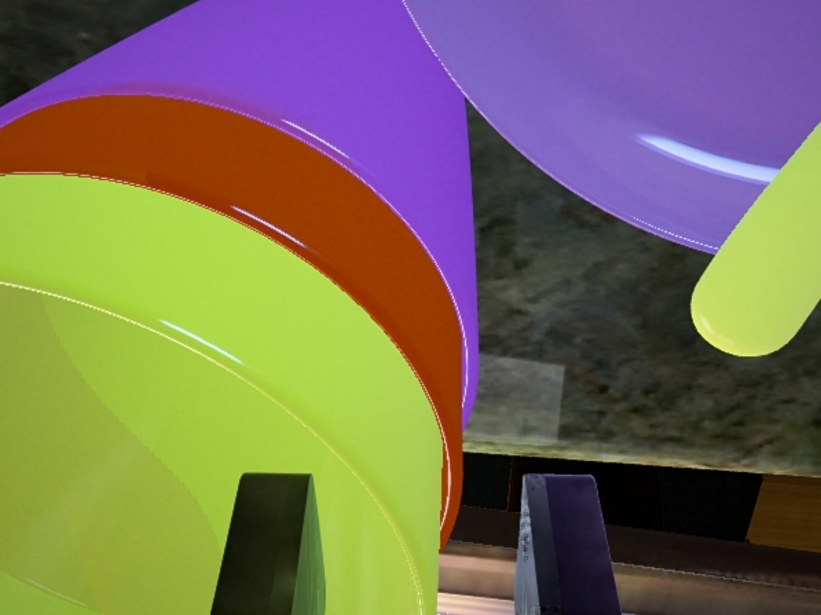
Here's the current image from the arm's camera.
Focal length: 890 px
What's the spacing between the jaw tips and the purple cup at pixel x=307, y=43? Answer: 66 millimetres
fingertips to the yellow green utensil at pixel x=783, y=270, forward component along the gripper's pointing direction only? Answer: 71 millimetres
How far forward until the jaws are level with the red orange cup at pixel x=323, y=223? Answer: 14 millimetres
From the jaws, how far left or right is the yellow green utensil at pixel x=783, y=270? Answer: 65 millimetres right
